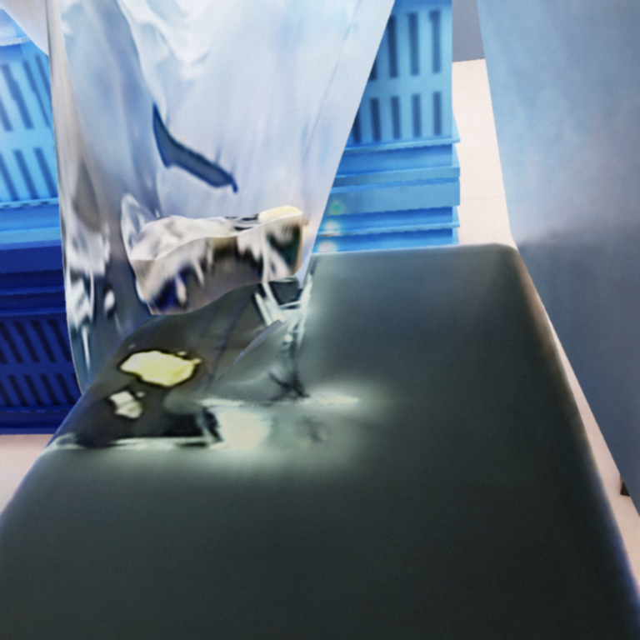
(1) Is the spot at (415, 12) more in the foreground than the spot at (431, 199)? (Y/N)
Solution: Y
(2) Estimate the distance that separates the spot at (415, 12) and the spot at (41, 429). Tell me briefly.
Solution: The straight-line distance between the spot at (415, 12) and the spot at (41, 429) is 73.5 centimetres.
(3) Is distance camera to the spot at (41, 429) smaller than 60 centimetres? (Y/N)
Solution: N
